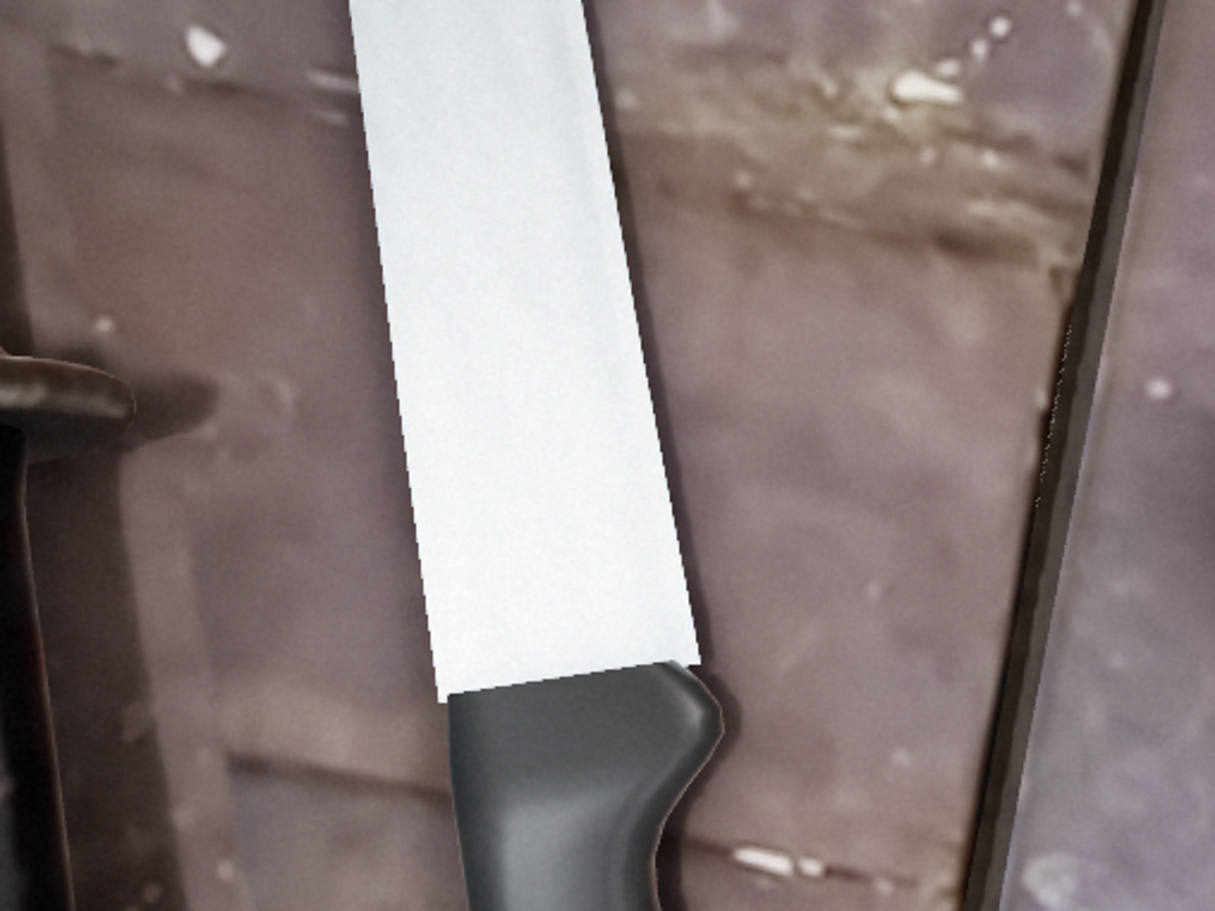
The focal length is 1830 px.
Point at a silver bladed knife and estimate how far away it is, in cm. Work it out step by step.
Pixel: (527, 642)
Endpoints: (418, 553), (674, 518)
Size in pixels = √((674 − 418)² + (553 − 518)²) = 258 px
True size ≈ 3.2 cm
Depth = focal length × true size ÷ size in pixels = 1830 × 3.2 ÷ 258 = 22.7 cm
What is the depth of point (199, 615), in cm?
23.8
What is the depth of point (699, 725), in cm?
22.6
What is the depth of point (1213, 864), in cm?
24.2
